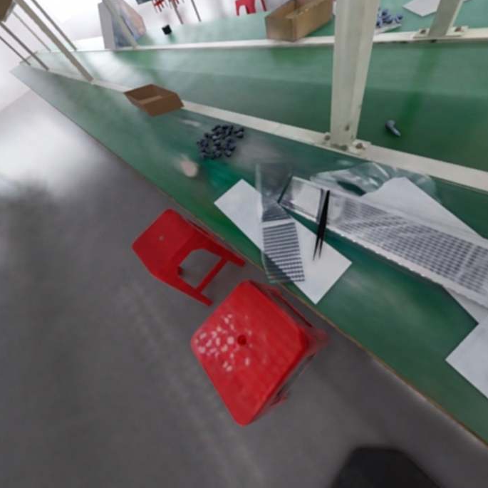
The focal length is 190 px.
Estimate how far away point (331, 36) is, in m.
0.641
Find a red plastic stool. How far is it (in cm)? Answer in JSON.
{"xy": [251, 319], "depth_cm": 55.2}
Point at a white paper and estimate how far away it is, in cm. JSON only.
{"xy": [404, 193], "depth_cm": 31.9}
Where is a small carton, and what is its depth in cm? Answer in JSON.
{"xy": [305, 18], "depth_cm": 66.4}
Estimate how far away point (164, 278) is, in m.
0.834
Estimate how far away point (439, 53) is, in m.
0.463
